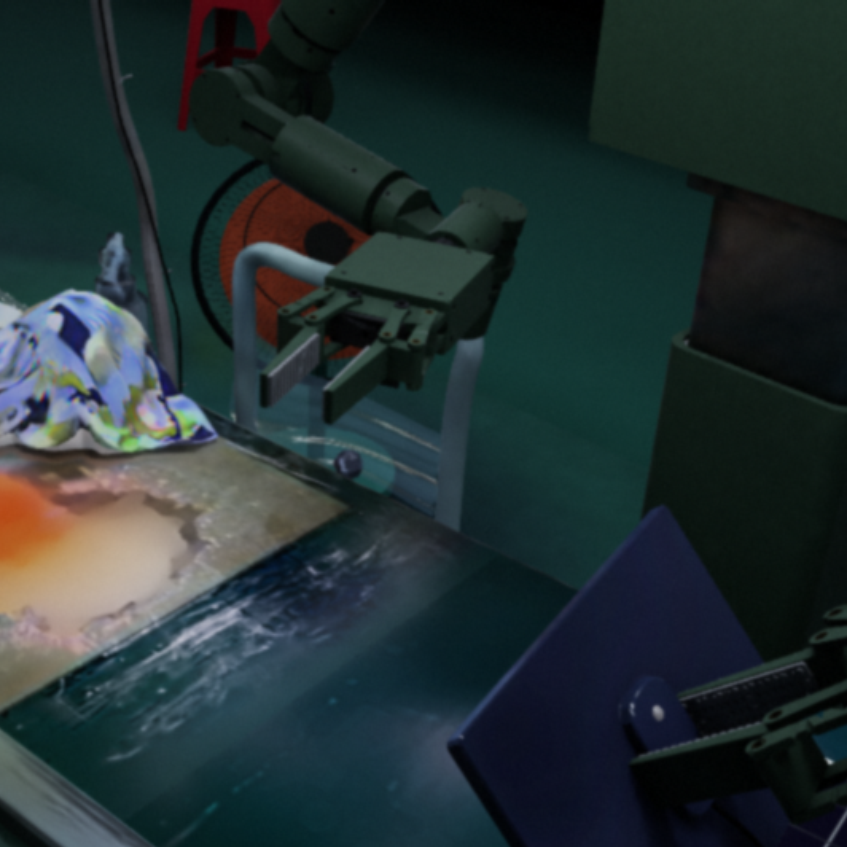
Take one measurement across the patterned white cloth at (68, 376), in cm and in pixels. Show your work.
Actual size ~ 13.1 cm
Edges: (63, 291), (73, 448)
Apparent size = sqrt((73 - 63)**2 + (448 - 291)**2) = 157 px
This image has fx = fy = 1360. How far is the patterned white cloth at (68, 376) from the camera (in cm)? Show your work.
Depth = focal length * actual size / apparent size = 1360 * 13.1 / 157 = 113.5 cm
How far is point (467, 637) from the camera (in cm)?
89.0
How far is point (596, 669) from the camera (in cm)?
58.8
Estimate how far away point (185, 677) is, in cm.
84.3
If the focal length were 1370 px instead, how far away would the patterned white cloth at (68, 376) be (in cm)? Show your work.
Depth = focal length * actual size / apparent size = 1370 * 13.1 / 157 = 114.3 cm
